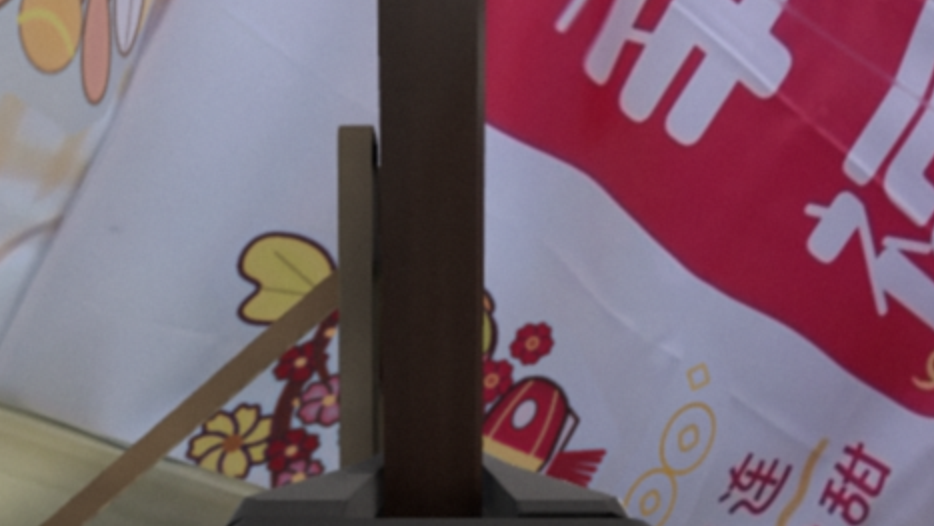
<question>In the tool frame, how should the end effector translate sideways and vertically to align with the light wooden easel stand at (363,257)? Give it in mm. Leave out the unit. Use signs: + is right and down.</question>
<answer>(-24, -59)</answer>
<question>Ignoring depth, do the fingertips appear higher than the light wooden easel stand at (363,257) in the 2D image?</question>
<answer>no</answer>
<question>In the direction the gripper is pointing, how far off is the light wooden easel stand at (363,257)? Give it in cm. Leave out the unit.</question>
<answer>3.4</answer>
